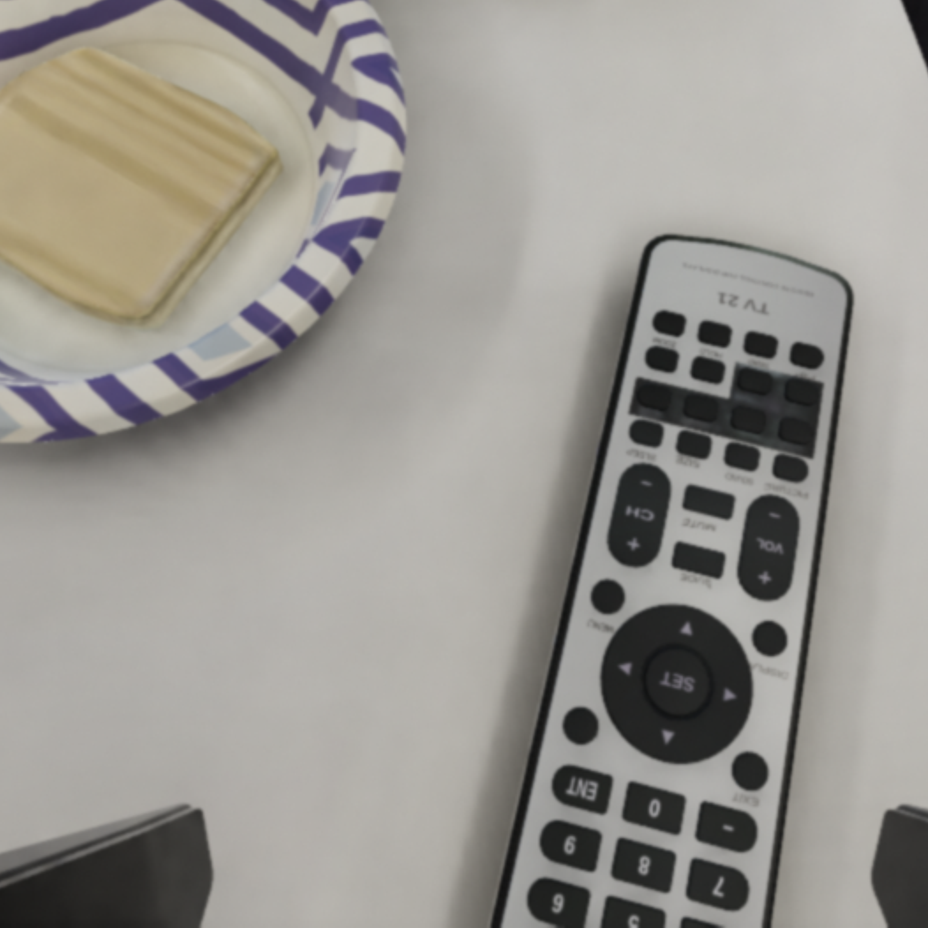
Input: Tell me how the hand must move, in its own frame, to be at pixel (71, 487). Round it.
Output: left by 4 inches, then down by 1 inch, then forward by 5 inches
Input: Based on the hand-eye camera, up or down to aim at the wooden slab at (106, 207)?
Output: up
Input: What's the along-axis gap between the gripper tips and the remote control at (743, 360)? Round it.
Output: 5 inches
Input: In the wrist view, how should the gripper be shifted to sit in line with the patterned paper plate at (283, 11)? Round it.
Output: left by 2 inches, then up by 3 inches
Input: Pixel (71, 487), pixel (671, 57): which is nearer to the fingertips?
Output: pixel (71, 487)
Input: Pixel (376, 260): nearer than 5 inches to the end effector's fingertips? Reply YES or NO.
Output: NO
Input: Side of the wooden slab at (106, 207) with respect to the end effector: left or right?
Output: left
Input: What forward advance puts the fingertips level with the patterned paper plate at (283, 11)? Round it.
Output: 7 inches
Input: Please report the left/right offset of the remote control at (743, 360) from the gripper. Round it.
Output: right by 2 inches
